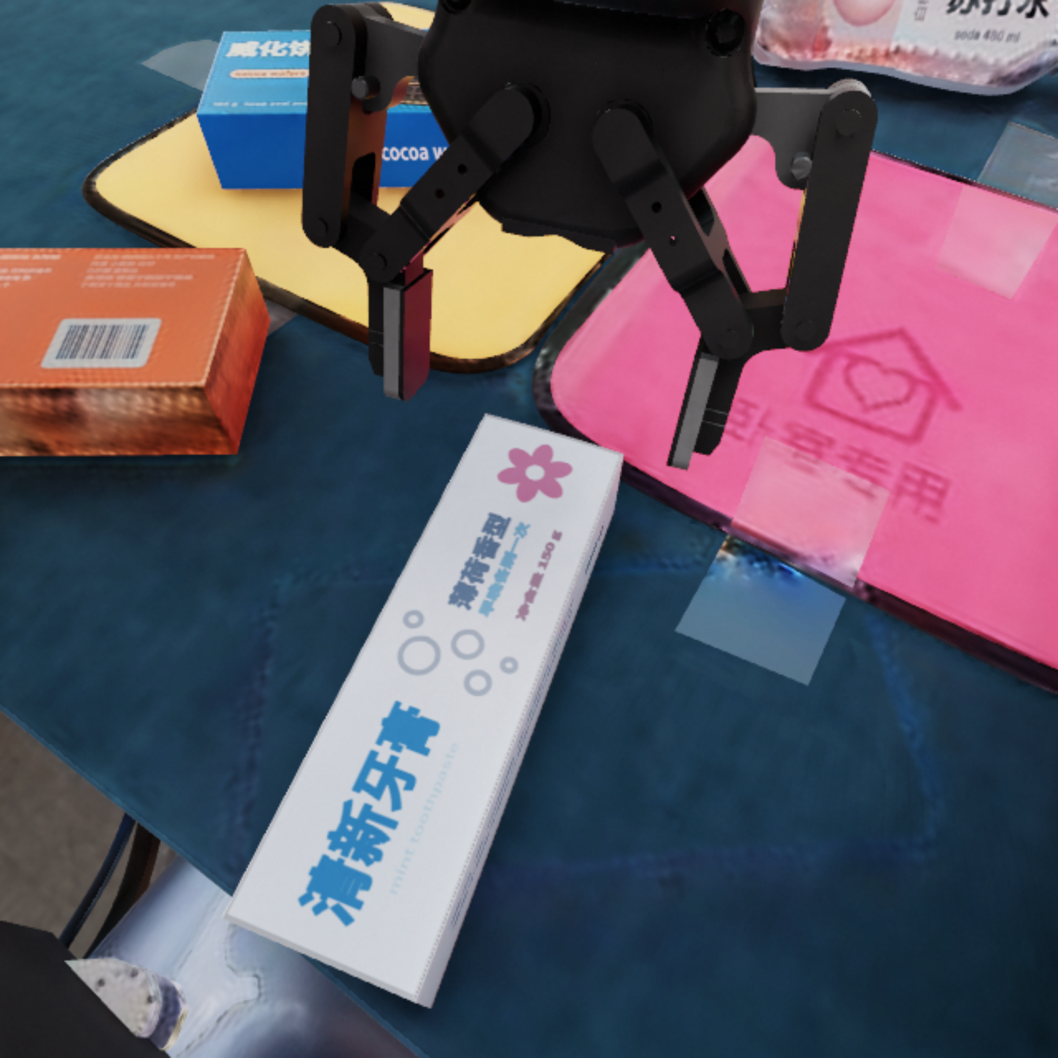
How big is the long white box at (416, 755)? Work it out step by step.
Physical size: about 18.7 cm
Endpoints: (326, 963), (558, 433)
Size in pixels = sqrt((558 - 326)^2 + (963 - 433)^2) = 579 px
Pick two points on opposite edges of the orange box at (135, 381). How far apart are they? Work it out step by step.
Physical size: about 9.7 cm
Endpoints: (135, 247), (135, 454)
Size in pixels = 454 - 247 = 207 px
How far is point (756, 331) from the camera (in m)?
0.207
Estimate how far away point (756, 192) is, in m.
0.451
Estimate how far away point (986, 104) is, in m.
0.511
